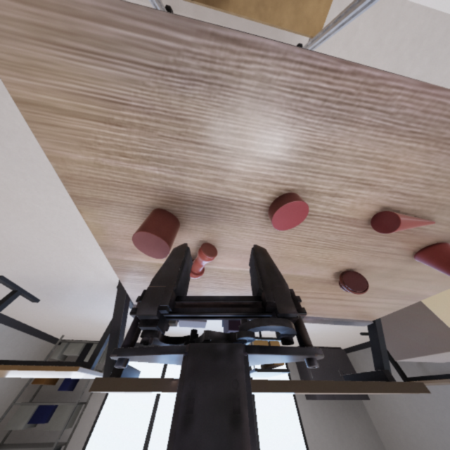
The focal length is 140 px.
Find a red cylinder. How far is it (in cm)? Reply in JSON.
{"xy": [151, 242], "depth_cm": 13.1}
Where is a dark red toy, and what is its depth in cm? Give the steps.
Pixel: (360, 285)
Edge pixels: (351, 292), (356, 272)
Size in pixels = √((356 − 351)² + (292 − 272)²) = 21 px
Physical size ≈ 3.4 cm
Distance from the camera = focal length × physical size ÷ size in pixels = 140 × 3.4 ÷ 21 = 22.7 cm
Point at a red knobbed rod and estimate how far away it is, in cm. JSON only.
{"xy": [207, 253], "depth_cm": 17.0}
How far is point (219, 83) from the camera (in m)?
0.092
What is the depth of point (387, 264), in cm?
21.6
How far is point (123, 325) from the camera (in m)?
0.283
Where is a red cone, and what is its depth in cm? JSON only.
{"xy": [382, 223], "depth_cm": 15.1}
